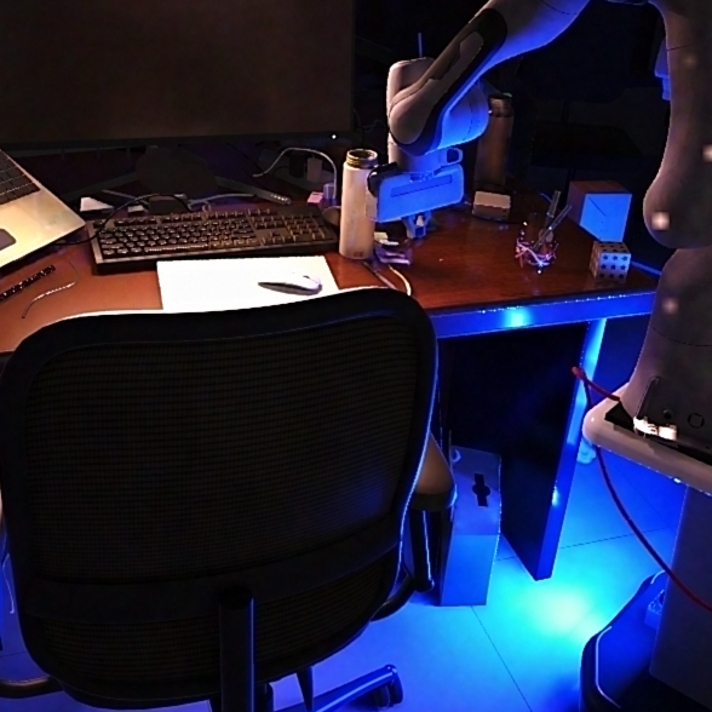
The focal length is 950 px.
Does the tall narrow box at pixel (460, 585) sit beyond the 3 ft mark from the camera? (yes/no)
Yes
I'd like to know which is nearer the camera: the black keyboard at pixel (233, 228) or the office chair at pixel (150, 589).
The office chair
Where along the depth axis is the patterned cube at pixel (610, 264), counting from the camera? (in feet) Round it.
6 ft
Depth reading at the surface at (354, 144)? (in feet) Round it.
8 ft
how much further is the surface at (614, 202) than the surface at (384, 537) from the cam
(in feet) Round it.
3 ft
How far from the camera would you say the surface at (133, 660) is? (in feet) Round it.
4 ft
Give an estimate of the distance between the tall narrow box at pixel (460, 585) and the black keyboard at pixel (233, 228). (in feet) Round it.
3 ft
